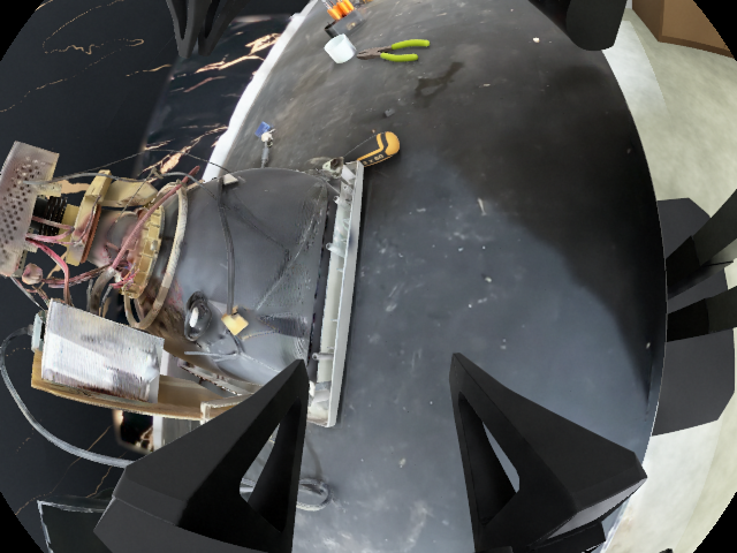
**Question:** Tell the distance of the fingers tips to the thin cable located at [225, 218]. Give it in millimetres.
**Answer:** 167 millimetres.

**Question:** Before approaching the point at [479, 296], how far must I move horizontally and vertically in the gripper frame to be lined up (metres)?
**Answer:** Right by 0.09 metres, down by 0.05 metres.

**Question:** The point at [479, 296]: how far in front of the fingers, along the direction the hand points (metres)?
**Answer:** 0.13 metres.

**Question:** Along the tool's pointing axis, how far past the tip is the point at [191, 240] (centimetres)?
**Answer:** 14 centimetres.

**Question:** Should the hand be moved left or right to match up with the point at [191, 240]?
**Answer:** Left.

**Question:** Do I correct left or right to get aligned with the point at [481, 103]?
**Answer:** Right.

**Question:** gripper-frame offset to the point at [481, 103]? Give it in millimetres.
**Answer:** Right by 129 millimetres, up by 137 millimetres, forward by 277 millimetres.

